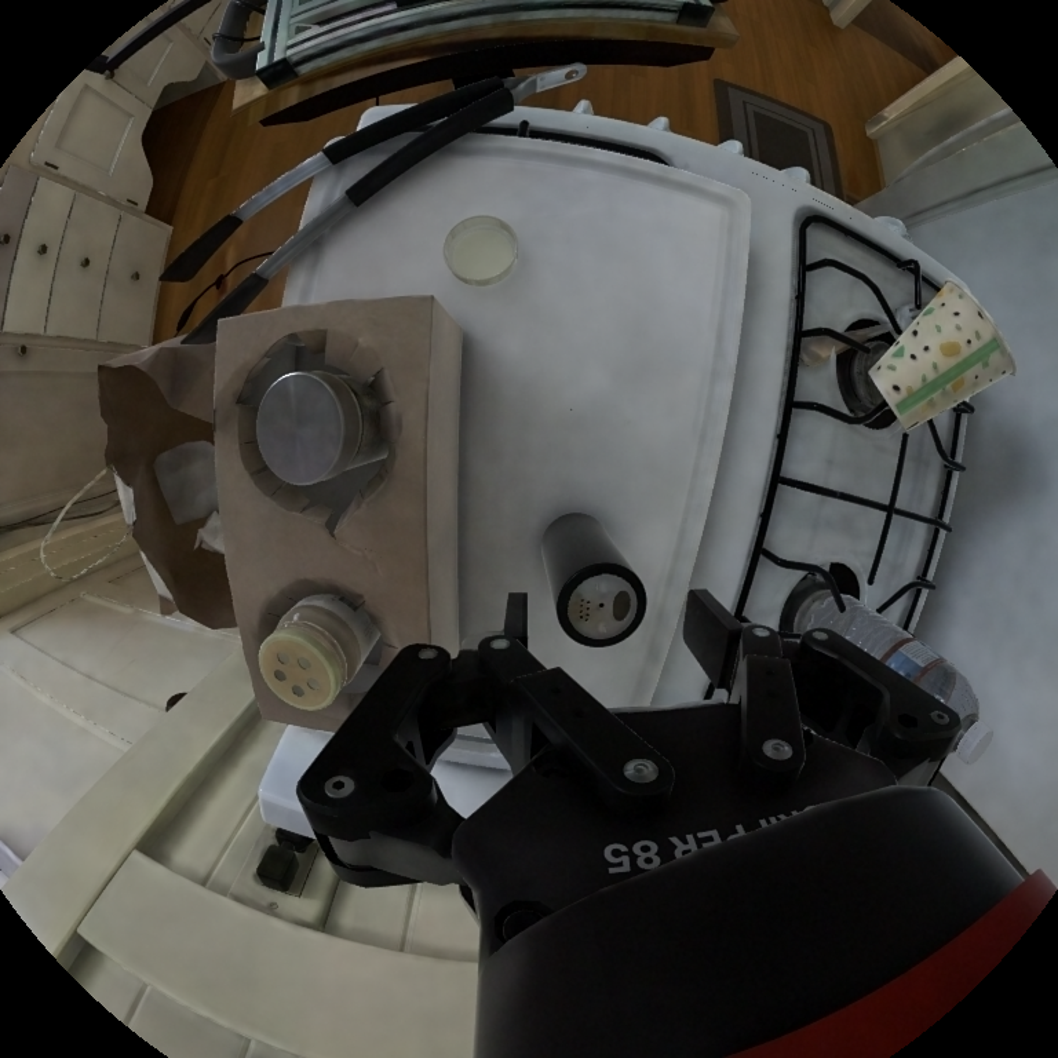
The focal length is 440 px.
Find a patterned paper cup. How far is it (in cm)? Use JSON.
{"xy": [927, 380], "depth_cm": 21.1}
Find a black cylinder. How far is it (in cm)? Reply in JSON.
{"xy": [597, 595], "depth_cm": 17.3}
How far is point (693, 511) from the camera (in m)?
0.260
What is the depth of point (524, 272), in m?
0.222
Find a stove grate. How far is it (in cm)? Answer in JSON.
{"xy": [850, 420], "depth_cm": 25.5}
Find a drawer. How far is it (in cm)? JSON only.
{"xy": [119, 292], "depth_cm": 82.6}
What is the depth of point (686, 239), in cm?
21.5
